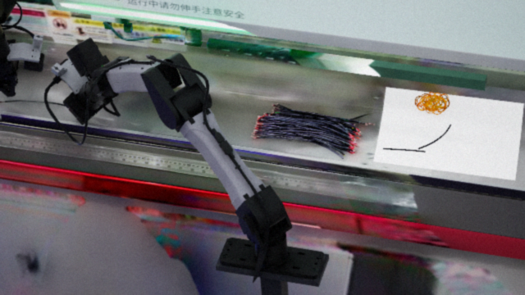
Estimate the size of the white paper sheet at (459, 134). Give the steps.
Actual size ≈ 29.7 cm
Edge pixels: (380, 124), (520, 142)
Size in the image = √((520 − 380)² + (142 − 124)²) = 141 px
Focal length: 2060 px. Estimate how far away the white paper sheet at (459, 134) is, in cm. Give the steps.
Distance = focal length × actual size / size in the image = 2060 × 29.7 / 141 = 433.9 cm
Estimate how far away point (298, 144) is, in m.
4.344
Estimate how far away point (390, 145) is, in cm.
432.1
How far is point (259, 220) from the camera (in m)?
3.968
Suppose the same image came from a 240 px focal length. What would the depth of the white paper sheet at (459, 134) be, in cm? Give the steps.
Distance = focal length × actual size / size in the image = 240 × 29.7 / 141 = 50.6 cm
